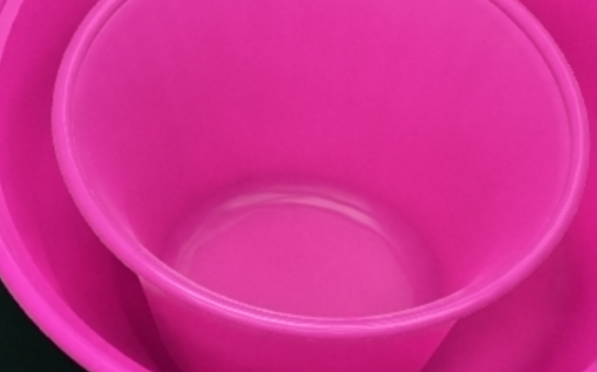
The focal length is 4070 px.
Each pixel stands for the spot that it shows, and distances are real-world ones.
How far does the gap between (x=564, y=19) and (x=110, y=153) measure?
13.6 centimetres

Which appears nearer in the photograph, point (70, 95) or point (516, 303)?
point (70, 95)

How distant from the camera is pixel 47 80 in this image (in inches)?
40.09

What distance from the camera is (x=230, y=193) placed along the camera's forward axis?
1042mm

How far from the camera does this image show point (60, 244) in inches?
39.54

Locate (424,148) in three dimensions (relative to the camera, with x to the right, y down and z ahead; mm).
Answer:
(32, -9, 1026)

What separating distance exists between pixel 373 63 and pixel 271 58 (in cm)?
2.6

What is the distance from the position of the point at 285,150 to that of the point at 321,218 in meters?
0.020

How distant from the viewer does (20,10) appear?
39.51 inches

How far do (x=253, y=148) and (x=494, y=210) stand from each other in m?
0.072

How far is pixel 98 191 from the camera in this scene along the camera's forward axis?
956 mm

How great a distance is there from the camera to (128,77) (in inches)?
39.16

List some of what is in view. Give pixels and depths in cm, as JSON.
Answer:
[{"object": "magenta cup", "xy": [310, 249], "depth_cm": 103.7}]

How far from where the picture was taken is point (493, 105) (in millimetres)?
1003

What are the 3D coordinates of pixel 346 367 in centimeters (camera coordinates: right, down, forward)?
(1.2, 4.4, 97.4)

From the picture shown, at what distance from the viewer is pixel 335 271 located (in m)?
1.033
